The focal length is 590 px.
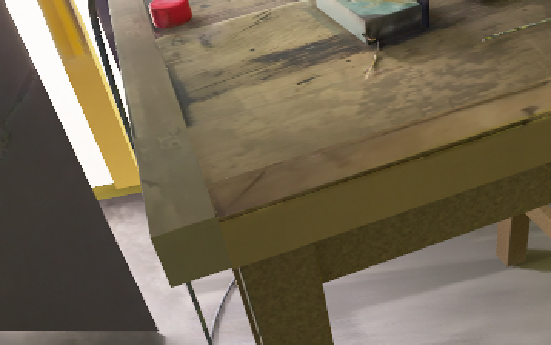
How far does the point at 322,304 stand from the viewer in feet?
1.194

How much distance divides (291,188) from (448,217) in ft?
0.465

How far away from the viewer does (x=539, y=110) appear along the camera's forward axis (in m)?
0.287

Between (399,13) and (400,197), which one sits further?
(399,13)

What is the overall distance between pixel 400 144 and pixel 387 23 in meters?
0.119

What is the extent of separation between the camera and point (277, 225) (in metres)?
0.276

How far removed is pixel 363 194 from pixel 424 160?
0.033 meters

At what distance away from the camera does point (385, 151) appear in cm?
28.2

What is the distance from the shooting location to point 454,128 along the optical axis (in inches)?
11.32

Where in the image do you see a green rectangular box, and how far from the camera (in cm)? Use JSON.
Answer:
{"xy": [380, 11], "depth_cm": 37.6}

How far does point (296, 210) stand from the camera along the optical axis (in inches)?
10.78

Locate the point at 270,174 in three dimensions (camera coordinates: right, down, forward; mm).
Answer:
(-2, 1, 284)

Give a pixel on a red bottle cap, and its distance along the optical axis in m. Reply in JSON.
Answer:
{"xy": [170, 5], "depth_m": 0.462}

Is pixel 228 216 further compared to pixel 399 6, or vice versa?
pixel 399 6

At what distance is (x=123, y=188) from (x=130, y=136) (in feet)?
3.368

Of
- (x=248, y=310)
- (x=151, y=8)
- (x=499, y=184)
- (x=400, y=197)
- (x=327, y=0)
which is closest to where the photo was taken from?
(x=400, y=197)

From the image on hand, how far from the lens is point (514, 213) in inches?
15.12

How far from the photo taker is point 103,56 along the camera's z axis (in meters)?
0.618

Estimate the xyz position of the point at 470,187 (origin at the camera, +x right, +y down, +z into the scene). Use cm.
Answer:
(9.9, 0.7, 29.7)
